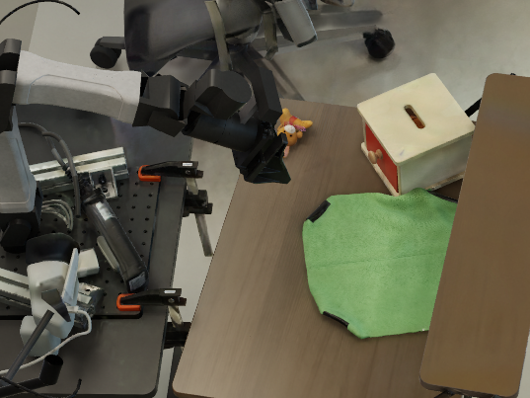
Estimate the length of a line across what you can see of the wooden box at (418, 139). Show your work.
Actual size ≈ 18.2 cm
Opposite edges: (396, 87), (439, 187)
Apparent size = √((439 - 396)² + (187 - 87)²) = 109 px
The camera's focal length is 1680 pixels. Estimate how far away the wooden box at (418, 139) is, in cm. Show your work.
Depth = focal length · actual size / apparent size = 1680 · 18.2 / 109 = 280.5 cm
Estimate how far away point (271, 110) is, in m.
2.481
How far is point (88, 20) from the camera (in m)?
4.150
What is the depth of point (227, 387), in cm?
259.7
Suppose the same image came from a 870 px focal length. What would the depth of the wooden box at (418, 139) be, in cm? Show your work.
Depth = focal length · actual size / apparent size = 870 · 18.2 / 109 = 145.3 cm
